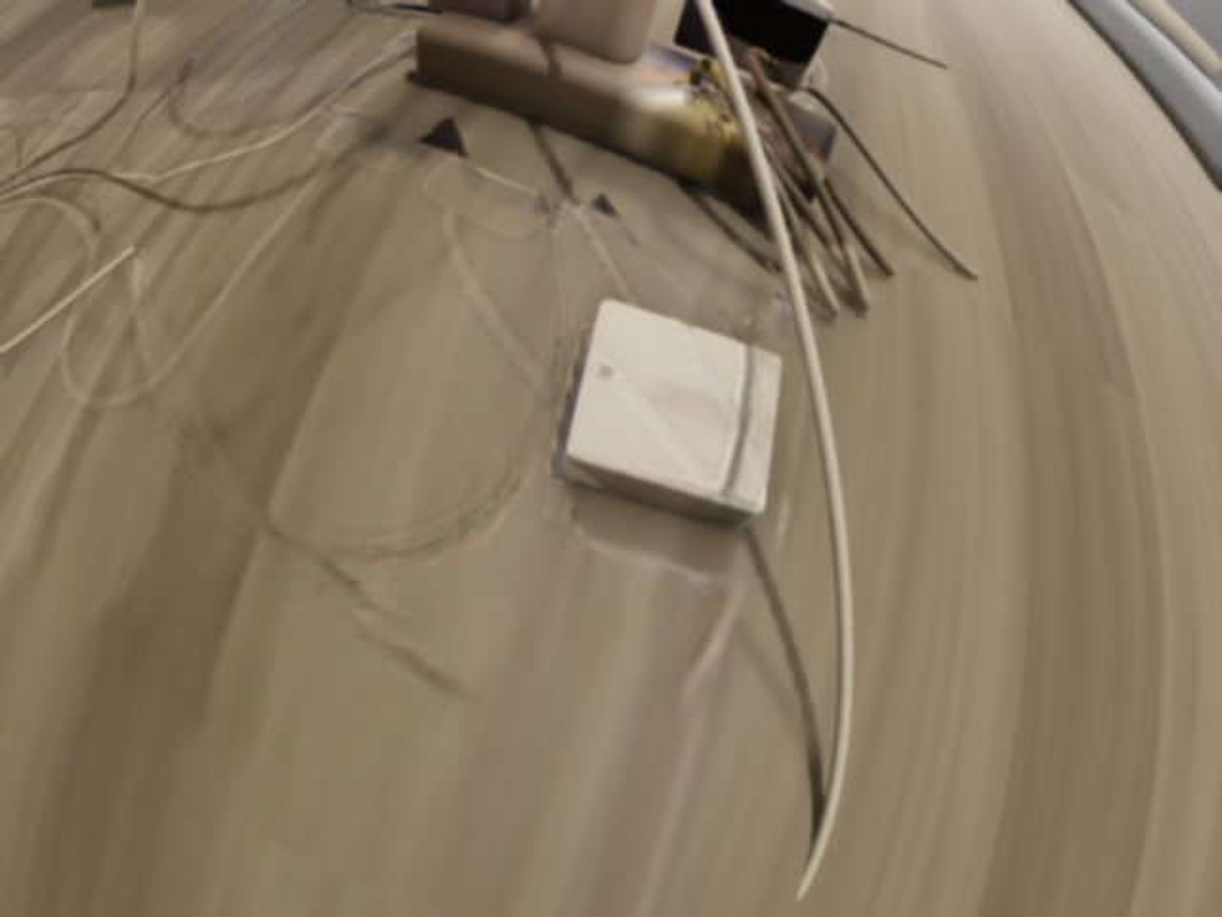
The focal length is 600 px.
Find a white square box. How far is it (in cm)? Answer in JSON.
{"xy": [692, 402], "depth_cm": 16.2}
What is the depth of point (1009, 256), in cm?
25.8
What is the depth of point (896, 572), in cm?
17.0
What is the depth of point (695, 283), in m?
0.20
